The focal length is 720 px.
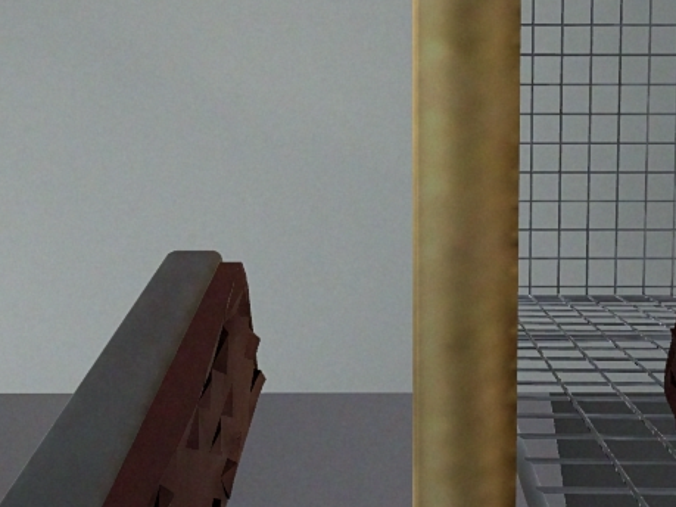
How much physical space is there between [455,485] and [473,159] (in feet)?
0.10

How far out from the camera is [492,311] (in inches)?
2.45

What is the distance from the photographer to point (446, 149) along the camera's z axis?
0.06 m

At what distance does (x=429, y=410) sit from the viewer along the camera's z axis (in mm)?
64

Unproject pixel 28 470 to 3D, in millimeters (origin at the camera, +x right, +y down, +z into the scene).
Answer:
(-20, 14, 49)

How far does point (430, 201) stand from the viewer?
2.44 inches

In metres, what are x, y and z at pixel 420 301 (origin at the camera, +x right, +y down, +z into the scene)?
(0.007, 0.004, 0.063)

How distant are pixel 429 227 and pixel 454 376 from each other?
0.01 meters

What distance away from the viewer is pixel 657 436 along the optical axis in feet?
0.47

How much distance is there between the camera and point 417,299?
2.48 inches

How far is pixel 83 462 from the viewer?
0.05 metres

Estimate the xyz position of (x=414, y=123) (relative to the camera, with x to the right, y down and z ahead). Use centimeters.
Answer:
(0.7, -1.1, 6.2)

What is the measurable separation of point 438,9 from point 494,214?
0.060 ft

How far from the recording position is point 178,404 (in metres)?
0.06

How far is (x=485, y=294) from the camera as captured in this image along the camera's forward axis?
62mm
